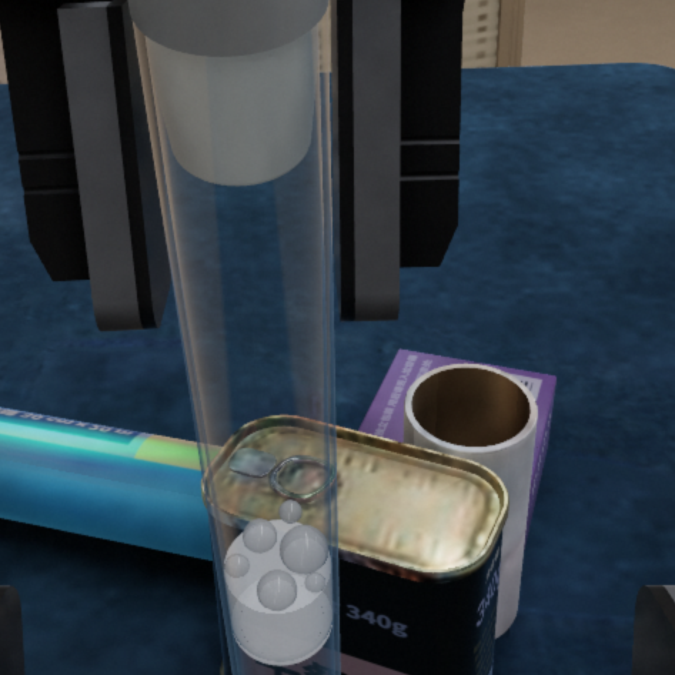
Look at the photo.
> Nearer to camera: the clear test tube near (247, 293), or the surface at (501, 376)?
the clear test tube near (247, 293)
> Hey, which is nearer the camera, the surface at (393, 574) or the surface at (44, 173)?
the surface at (44, 173)
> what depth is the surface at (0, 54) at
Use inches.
46.0 inches
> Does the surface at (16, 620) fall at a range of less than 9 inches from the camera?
yes
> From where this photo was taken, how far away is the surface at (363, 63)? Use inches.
5.0 inches
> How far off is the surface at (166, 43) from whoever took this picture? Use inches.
4.7 inches
